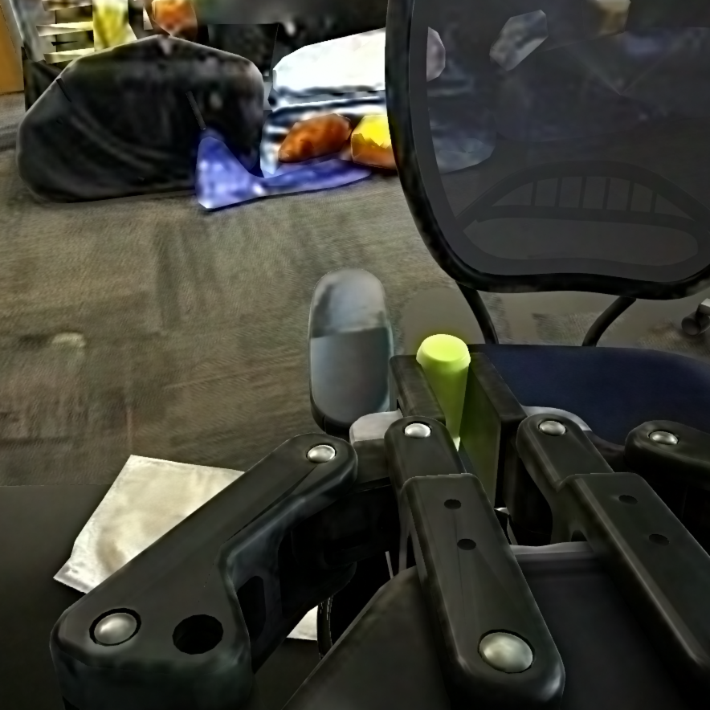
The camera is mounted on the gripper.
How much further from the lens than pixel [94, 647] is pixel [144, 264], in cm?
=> 185.4 cm
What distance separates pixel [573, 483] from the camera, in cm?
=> 10.2 cm
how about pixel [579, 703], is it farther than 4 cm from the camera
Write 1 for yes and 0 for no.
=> 1
